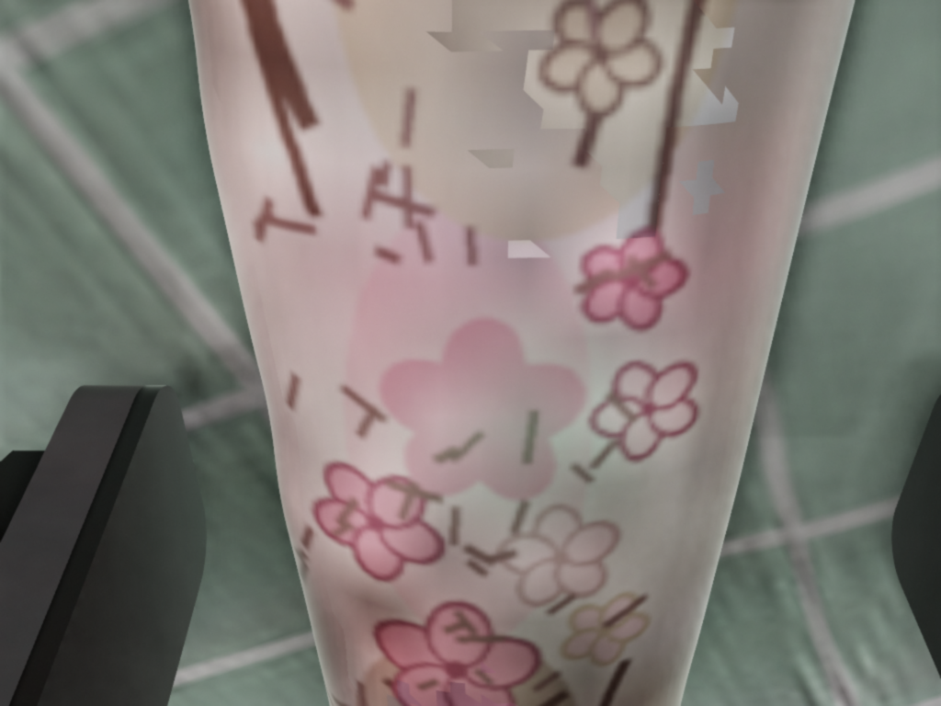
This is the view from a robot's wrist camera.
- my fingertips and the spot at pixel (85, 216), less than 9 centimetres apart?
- Yes.
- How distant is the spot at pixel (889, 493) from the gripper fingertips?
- 42 millimetres.
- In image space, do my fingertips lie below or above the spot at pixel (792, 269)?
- Below.
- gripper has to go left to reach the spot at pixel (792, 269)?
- No.
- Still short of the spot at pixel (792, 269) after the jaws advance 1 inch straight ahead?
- No.
